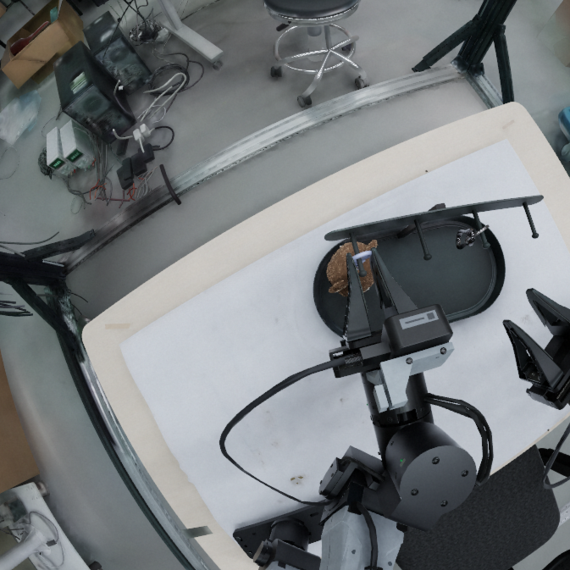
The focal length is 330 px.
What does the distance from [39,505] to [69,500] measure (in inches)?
7.42

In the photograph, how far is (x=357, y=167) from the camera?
51.2 centimetres

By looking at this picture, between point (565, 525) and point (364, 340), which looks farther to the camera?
point (565, 525)

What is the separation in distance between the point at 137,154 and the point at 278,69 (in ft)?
2.211

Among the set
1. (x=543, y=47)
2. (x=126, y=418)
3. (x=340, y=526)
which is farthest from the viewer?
(x=543, y=47)

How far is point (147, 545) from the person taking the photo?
1126 mm

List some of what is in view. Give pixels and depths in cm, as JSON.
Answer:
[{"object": "stool", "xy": [329, 3], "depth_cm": 73.3}]

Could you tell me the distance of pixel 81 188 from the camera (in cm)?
130.2

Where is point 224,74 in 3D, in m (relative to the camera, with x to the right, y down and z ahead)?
(-0.294, -0.935, 1.254)

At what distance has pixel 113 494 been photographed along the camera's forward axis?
116.6 cm

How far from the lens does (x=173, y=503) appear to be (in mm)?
507

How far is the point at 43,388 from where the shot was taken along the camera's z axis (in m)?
1.255

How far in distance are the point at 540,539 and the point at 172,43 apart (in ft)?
8.192

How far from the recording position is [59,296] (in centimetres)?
121.1

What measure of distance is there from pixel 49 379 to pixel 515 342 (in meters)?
1.718

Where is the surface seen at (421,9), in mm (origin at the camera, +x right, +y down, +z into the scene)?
(633, -1426, 1169)

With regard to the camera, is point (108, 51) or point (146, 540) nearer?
point (108, 51)

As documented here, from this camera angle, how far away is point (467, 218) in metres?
0.434
